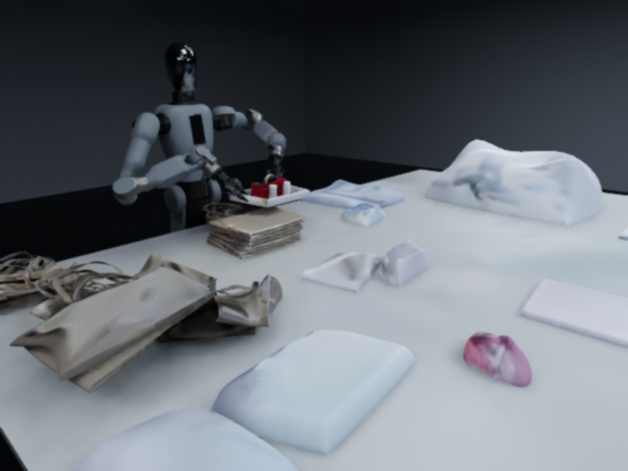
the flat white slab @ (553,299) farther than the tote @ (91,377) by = 0.50 m
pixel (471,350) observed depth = 1.21 m
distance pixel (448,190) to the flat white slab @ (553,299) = 1.33 m
